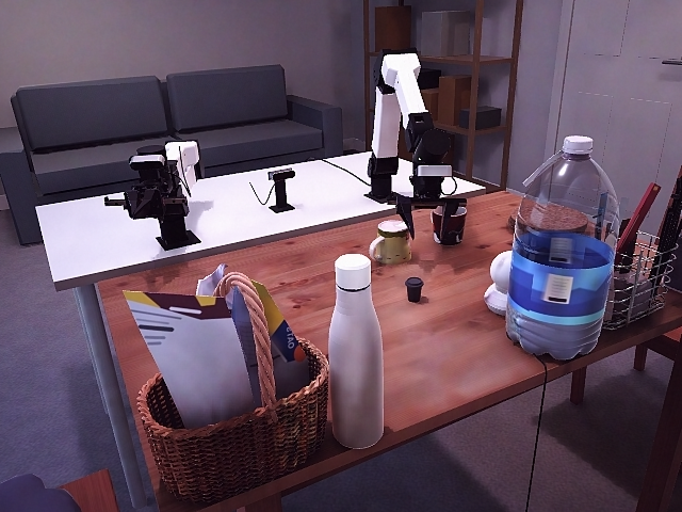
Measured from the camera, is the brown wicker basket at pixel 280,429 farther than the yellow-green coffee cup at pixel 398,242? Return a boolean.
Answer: False
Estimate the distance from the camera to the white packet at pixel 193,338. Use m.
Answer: Depth: 0.59 m.
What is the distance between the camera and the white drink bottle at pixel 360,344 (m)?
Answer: Roughly 0.66 m.
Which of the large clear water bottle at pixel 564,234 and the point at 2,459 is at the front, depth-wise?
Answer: The large clear water bottle at pixel 564,234, it seems.
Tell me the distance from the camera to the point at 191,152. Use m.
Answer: Roughly 1.46 m.
